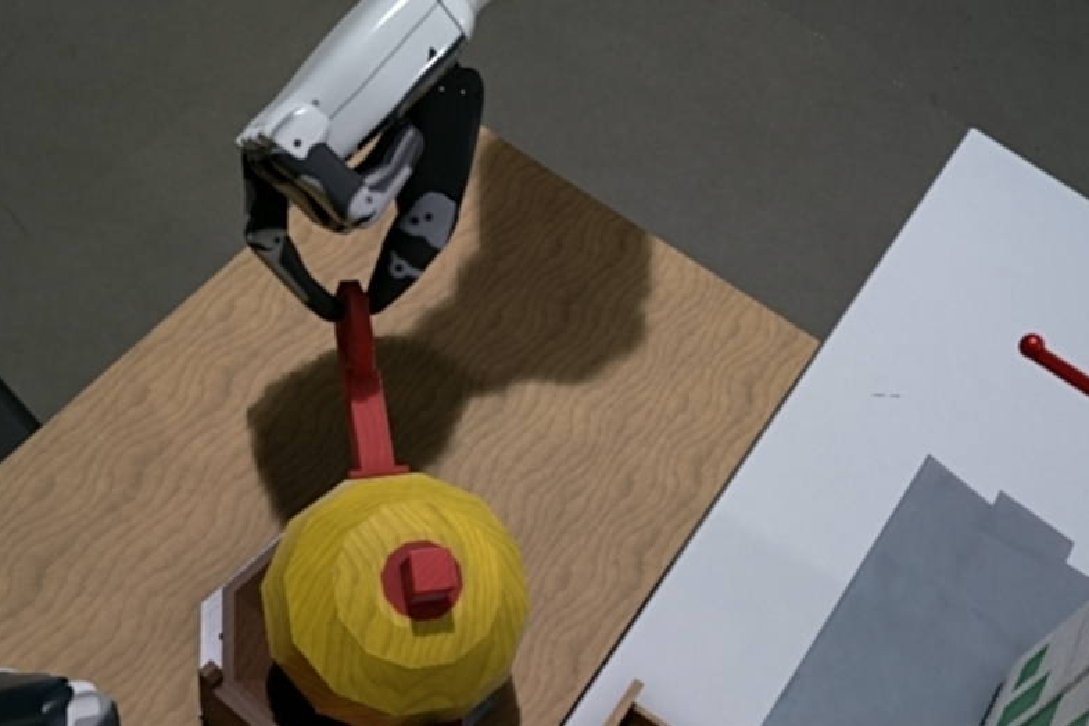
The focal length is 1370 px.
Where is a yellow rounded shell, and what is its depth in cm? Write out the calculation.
Pixel: (427, 614)
Endpoints: (284, 534), (527, 595)
Size in pixels = sqrt((527 - 284)^2 + (595 - 534)^2) = 251 px
Real size ≈ 9.6 cm
Depth = focal length * real size / size in pixels = 1370 * 9.6 / 251 = 52.4 cm
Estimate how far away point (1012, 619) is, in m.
0.715
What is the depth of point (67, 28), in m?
1.716
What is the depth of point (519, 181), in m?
0.774
